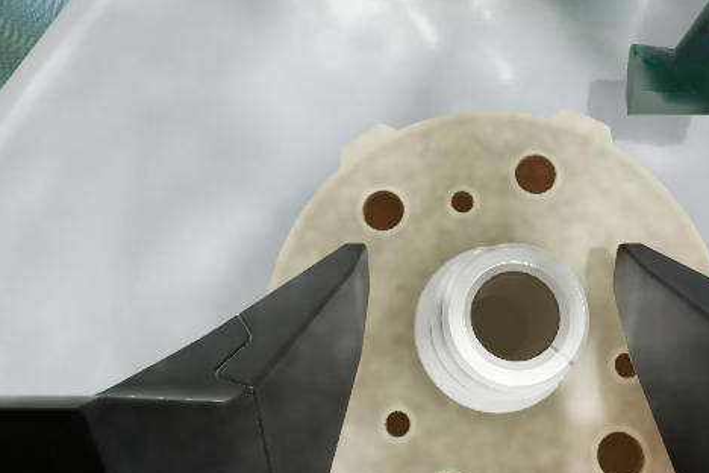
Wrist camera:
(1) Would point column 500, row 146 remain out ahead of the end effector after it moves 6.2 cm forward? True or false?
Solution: False
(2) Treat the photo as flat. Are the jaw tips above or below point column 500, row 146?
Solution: Below
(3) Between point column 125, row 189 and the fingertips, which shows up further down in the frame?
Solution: The fingertips
